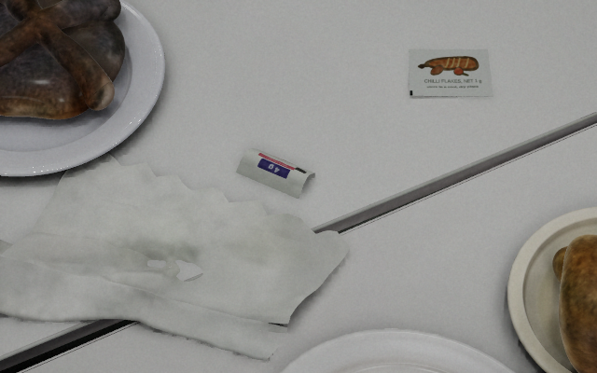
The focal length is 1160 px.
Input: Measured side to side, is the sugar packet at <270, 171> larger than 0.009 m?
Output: yes
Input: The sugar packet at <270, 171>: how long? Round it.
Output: 0.05 m
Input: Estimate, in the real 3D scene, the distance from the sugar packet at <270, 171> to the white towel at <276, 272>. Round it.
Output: 0.08 m
